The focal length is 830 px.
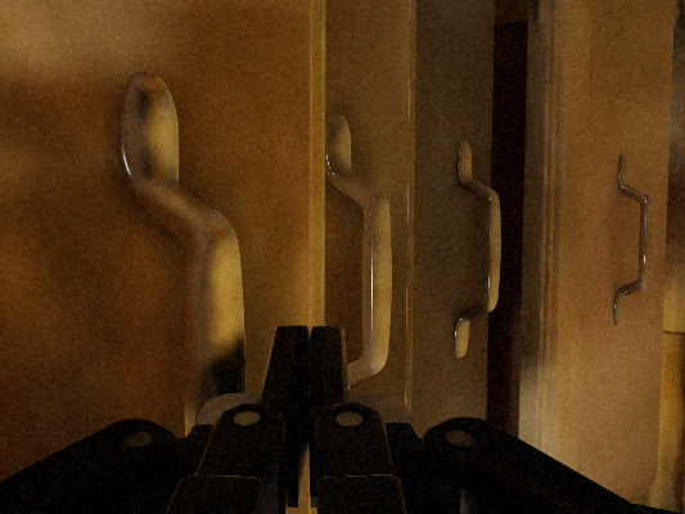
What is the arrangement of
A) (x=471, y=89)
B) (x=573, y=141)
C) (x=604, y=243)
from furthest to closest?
(x=604, y=243) → (x=573, y=141) → (x=471, y=89)

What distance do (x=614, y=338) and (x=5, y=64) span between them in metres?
0.57

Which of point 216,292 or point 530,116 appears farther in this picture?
point 530,116

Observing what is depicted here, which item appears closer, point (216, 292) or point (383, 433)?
point (383, 433)

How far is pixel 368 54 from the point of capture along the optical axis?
13.45 inches

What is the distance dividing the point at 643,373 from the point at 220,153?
1.974 feet

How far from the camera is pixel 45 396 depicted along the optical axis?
0.16 m

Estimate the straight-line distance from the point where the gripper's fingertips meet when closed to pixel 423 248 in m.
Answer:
0.28

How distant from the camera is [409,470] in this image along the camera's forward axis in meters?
0.14

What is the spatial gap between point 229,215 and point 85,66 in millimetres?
51

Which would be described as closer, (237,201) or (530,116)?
(237,201)

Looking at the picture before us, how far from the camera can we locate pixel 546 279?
0.53 metres

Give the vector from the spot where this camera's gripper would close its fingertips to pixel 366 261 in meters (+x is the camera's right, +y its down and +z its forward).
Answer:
(0.016, -0.022, 0.124)

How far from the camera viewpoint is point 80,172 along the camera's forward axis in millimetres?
165

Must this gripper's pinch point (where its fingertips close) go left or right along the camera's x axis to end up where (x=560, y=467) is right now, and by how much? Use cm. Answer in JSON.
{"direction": "right", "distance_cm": 4.1}

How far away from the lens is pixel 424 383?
1.533ft

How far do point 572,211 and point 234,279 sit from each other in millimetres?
420

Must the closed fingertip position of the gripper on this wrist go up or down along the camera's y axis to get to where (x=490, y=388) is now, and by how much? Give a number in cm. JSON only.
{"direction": "down", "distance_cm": 10.8}

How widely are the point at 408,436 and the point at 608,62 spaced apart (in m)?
0.51

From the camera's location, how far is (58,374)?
0.535ft

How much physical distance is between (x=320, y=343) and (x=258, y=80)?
7.2 centimetres

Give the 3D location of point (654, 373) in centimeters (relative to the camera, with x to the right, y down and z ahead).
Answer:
(27.9, 10.4, 74.3)

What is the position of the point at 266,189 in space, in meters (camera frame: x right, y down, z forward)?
(-0.019, -0.017, 0.211)

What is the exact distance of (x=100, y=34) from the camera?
0.17m

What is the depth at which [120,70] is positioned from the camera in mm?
172

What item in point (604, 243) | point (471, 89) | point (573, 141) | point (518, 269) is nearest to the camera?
point (471, 89)

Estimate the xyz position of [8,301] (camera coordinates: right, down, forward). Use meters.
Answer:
(-0.061, 0.008, 0.153)
